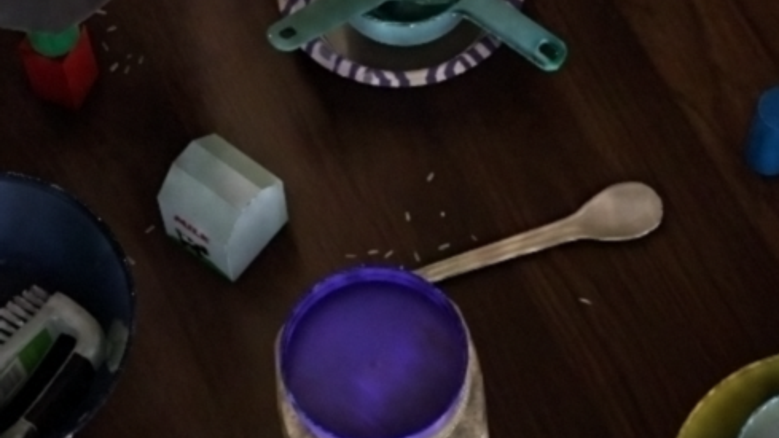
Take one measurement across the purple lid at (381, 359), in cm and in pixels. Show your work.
True span ≈ 9.3 cm
Edges: (279, 359), (467, 359)
Span in pixels = 467 - 279 = 188 px
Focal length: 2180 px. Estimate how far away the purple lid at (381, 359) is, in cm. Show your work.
Depth = focal length * true span / span in pixels = 2180 * 9.3 / 188 = 107.8 cm
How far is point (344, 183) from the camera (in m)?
1.293
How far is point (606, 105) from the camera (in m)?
1.322
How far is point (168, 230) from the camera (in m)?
1.264
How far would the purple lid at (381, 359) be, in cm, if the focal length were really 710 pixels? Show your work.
Depth = focal length * true span / span in pixels = 710 * 9.3 / 188 = 35.1 cm
